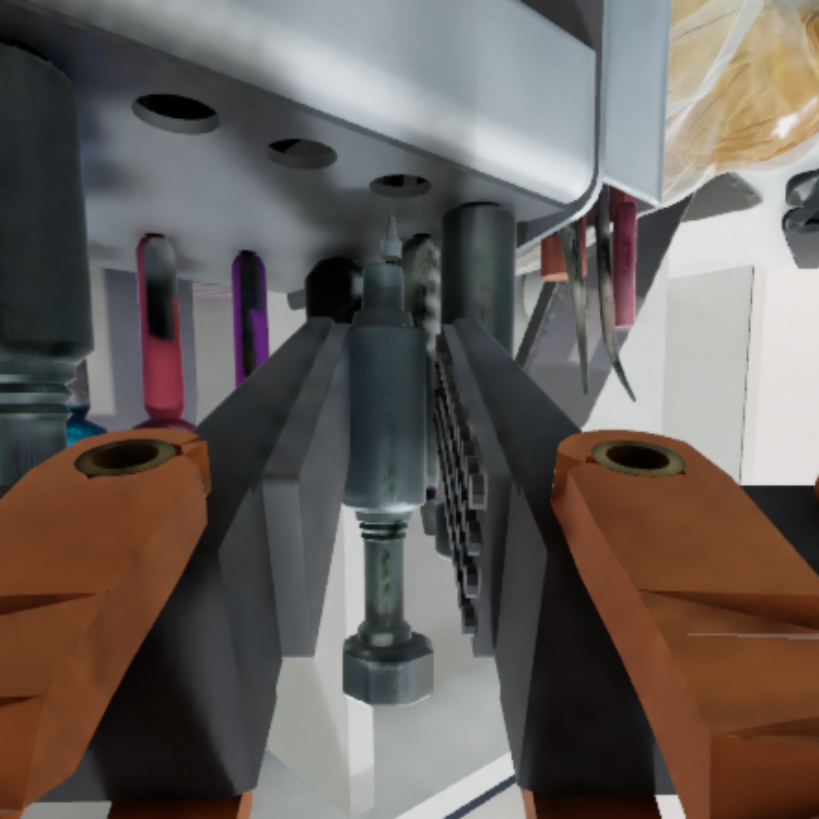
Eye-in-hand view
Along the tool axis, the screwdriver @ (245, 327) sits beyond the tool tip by 4.9 cm.
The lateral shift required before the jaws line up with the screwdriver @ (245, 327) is 3.7 cm to the left.
